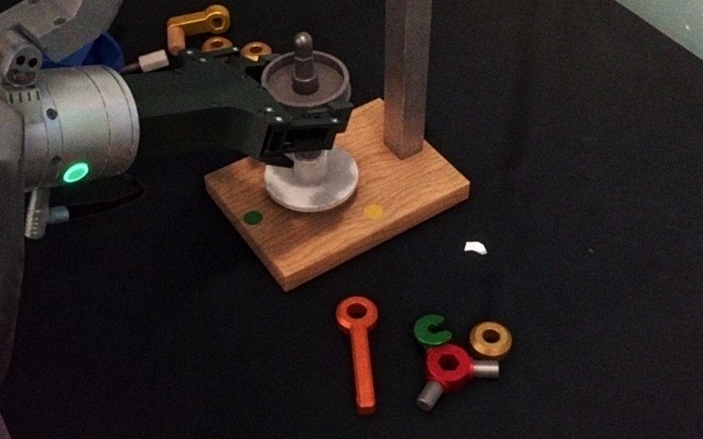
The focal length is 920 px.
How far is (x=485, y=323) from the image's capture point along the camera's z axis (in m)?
0.56

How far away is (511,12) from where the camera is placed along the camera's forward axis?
80.6 cm

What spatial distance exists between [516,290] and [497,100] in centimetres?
19.4

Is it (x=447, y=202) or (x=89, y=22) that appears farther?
(x=447, y=202)

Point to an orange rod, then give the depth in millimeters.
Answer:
[366,392], 533 millimeters

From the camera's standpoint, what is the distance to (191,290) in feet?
1.97

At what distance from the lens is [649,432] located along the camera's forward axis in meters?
0.53

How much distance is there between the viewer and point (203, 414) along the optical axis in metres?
0.54

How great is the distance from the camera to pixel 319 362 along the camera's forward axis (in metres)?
0.56

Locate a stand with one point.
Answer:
[279, 223]

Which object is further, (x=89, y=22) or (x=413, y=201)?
(x=413, y=201)

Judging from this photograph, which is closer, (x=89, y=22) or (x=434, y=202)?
(x=89, y=22)

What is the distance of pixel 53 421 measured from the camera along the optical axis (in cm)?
53.7

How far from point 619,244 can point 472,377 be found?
0.513 feet

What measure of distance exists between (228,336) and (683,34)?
476 mm

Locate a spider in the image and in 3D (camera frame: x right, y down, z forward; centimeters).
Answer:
[443,380], at (5.4, 9.4, 53.6)

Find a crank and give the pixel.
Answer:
[176, 42]

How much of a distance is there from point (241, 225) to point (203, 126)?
13.9 centimetres

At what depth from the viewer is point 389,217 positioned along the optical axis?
617 mm

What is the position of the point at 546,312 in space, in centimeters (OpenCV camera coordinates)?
(12.4, 5.9, 58.4)

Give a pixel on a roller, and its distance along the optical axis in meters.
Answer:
[477, 348], 0.554 meters

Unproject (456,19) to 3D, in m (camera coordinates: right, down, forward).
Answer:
(0.092, -0.175, 0.800)

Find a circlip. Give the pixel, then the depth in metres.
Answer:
(431, 321), 0.562 metres
